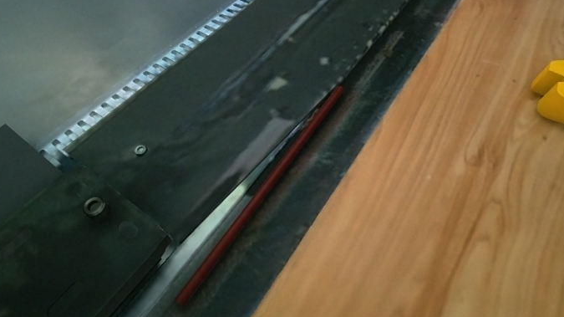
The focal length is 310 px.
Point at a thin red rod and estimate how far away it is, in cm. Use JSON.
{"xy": [196, 276], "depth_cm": 15.0}
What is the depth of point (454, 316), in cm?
13.7
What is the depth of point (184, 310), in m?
0.15
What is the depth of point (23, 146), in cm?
18.0
